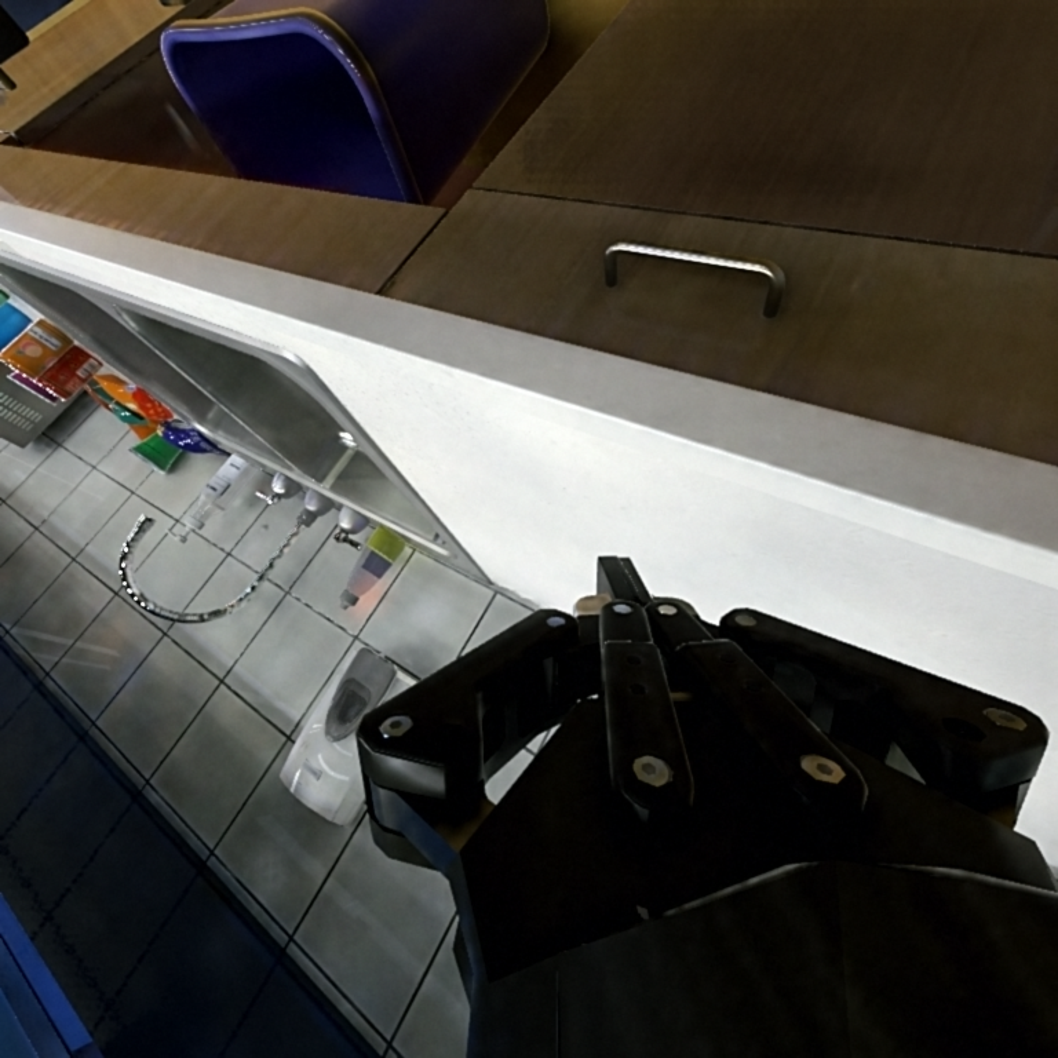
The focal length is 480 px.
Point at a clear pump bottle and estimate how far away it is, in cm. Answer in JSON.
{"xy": [211, 502], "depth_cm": 101.1}
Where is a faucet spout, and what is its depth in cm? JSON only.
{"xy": [272, 564], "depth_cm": 92.2}
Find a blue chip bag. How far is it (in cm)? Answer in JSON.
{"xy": [171, 430], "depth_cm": 111.5}
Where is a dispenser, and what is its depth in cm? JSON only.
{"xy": [357, 693], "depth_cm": 74.3}
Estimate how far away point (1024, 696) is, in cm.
25.4
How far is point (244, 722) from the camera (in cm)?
88.0
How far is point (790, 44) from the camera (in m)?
0.390
